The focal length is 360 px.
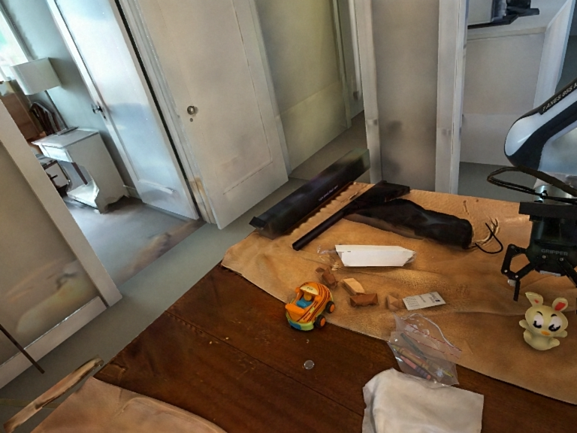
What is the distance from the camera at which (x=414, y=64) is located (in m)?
2.017

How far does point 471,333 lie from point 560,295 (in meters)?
0.219

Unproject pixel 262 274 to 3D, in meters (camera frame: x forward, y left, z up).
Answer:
(1.009, 0.073, -0.163)

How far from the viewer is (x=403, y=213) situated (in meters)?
1.018

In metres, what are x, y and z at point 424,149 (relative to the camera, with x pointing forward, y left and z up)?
(2.250, -0.851, 0.415)

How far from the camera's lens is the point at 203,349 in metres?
0.841

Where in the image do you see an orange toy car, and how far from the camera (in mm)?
[306, 304], 833 mm

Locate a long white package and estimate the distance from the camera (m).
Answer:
[365,254], 0.899 m

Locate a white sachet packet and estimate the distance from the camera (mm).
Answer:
(420, 300), 806 mm

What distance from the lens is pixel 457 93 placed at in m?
1.997

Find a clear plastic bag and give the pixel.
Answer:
(412, 352)

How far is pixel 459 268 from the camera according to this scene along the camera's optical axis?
0.873 meters

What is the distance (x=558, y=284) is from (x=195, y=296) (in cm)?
87.5

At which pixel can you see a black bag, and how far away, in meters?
(460, 238), 0.910 meters

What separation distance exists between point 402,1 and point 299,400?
1985mm

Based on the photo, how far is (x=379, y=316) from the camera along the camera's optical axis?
79.5 centimetres

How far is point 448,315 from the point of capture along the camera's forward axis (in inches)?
30.27

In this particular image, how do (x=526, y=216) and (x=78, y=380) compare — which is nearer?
(x=78, y=380)

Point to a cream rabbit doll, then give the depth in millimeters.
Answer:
[538, 324], 627 millimeters

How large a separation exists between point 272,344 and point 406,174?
1896 mm

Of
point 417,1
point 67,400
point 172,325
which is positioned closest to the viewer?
point 67,400

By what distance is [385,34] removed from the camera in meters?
2.023

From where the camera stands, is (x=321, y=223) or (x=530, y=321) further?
(x=321, y=223)
